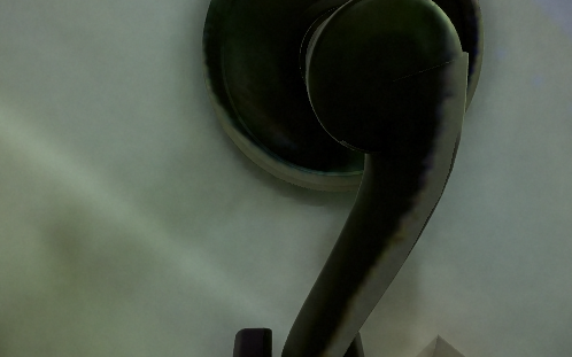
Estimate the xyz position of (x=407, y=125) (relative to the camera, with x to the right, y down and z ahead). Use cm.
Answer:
(1.9, -0.8, 9.3)

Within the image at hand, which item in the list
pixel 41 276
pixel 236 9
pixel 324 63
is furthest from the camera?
pixel 41 276

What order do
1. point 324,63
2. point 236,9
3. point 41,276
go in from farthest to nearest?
point 41,276, point 236,9, point 324,63

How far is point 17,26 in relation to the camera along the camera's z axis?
0.138 m

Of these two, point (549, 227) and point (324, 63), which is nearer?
point (324, 63)

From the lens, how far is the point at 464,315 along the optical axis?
6.26 inches

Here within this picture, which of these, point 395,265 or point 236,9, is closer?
point 395,265

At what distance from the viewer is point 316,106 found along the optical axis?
0.094 metres

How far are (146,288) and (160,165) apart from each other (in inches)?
1.34

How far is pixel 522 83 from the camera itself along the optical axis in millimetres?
145

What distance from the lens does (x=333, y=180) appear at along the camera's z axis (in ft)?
0.468

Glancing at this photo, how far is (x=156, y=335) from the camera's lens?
15.9cm

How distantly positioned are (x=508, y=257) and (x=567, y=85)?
0.153 ft

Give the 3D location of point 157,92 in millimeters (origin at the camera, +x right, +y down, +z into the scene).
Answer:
(-31, -21, 142)

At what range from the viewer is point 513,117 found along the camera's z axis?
14.7cm

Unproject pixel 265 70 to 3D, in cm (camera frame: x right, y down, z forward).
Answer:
(-0.5, -2.5, 13.6)

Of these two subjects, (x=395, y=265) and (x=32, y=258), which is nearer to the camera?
(x=395, y=265)

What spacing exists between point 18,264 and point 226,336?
58 millimetres

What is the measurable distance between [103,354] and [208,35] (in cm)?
9.1

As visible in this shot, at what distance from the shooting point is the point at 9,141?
0.475 feet

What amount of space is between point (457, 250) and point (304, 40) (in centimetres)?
7.2

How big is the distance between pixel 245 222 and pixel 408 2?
0.078m

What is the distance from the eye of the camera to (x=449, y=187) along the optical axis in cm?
15.1
